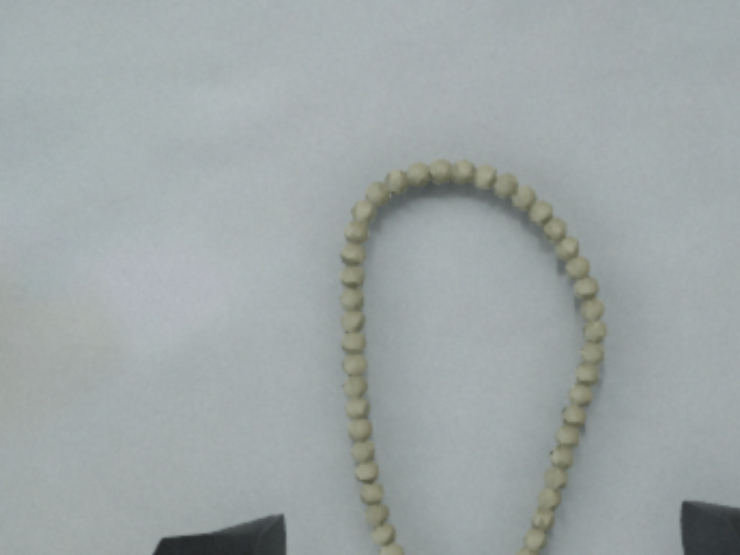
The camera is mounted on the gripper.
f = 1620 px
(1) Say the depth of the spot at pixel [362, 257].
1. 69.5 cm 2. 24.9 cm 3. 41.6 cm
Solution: 2
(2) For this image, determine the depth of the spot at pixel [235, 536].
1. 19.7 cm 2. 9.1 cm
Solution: 1
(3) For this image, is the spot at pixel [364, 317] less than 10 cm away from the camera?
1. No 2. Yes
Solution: 1
